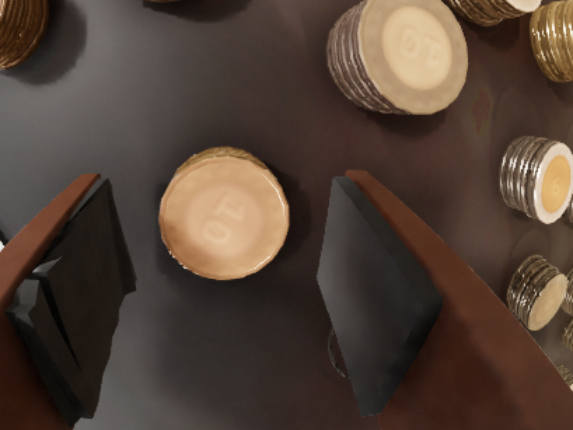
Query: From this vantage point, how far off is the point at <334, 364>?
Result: Roughly 10.9 centimeters.
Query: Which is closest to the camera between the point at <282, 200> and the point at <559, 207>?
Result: The point at <282, 200>, I think.
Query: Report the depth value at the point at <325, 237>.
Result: Roughly 6.9 centimeters from the viewpoint.
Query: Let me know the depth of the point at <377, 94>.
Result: About 6.4 centimeters from the camera.
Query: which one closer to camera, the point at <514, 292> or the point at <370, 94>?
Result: I'd say the point at <370, 94>.
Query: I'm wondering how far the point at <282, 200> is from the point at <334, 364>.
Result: Around 7.2 centimeters, point to point.
